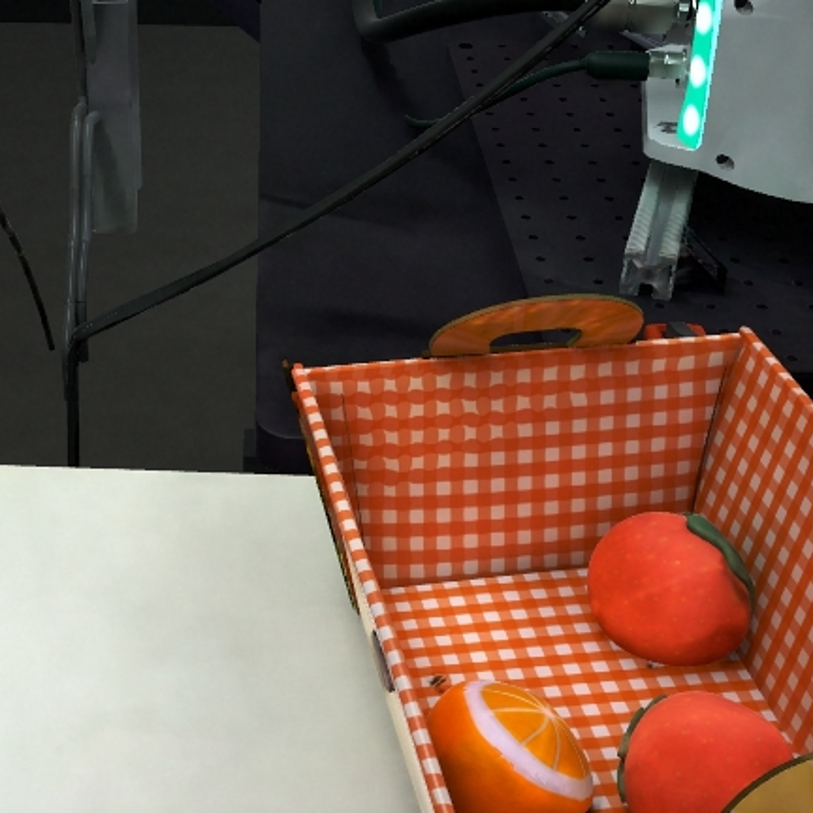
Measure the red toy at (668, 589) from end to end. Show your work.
Actual span: about 5.9 cm
Edge pixels: (587, 589), (754, 589)
Span in pixels = 754 - 587 = 167 px
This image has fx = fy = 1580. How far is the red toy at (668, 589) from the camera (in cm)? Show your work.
Distance from the camera = focal length * actual span / span in pixels = 1580 * 5.9 / 167 = 55.8 cm
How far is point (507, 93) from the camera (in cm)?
87.3
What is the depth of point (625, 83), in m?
1.048
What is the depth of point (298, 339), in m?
0.783
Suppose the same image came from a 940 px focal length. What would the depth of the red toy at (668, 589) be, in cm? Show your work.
Distance from the camera = focal length * actual span / span in pixels = 940 * 5.9 / 167 = 33.2 cm
